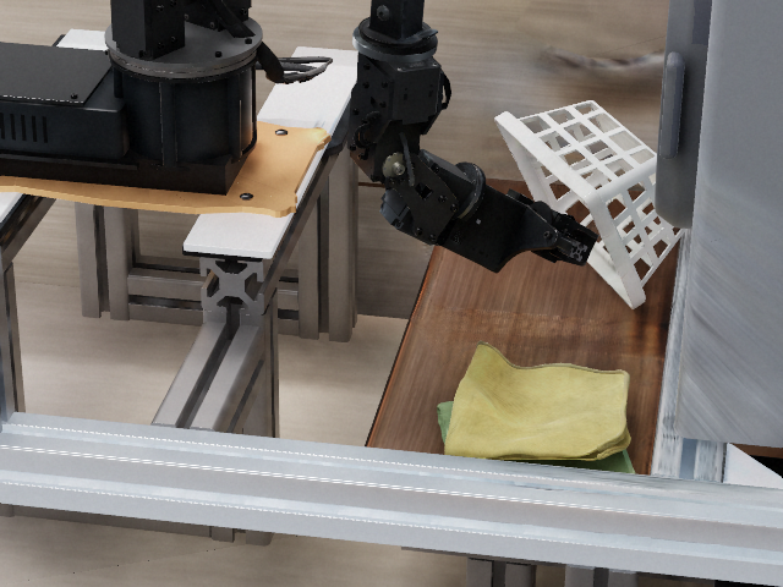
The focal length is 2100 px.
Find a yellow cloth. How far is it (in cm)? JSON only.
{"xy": [565, 429], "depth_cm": 122.7}
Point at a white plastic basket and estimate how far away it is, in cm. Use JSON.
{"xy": [519, 143], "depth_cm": 147.9}
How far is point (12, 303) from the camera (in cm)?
136.6
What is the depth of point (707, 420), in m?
1.184
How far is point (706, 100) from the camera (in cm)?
109.6
